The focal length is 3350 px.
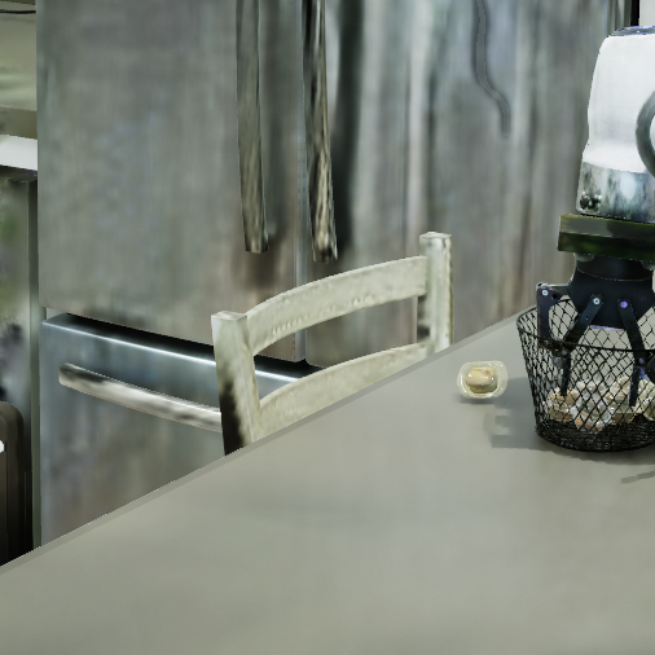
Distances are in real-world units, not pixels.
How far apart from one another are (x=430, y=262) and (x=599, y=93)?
0.687 meters

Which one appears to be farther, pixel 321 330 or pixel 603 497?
pixel 321 330

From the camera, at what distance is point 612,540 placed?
2889 mm

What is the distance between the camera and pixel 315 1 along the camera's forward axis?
3978 mm

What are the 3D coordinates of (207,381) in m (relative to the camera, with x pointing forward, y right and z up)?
(4.275, -0.153, -0.069)

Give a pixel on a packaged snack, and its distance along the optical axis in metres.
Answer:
[473,378], 3.264 metres

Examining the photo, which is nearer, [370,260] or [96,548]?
[96,548]

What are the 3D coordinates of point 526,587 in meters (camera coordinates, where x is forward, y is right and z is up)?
(2.774, 0.165, -0.215)

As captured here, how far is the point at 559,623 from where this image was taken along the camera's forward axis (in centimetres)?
269.3

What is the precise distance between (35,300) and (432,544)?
1.792 m

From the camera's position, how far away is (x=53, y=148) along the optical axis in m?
4.351

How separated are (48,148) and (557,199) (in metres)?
0.752

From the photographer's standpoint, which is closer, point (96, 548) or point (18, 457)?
point (96, 548)

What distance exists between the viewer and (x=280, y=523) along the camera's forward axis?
292.3cm

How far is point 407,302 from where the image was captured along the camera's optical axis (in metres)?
4.088

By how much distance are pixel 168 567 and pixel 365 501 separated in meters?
0.244

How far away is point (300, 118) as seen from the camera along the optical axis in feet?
13.492

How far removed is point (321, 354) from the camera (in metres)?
4.168
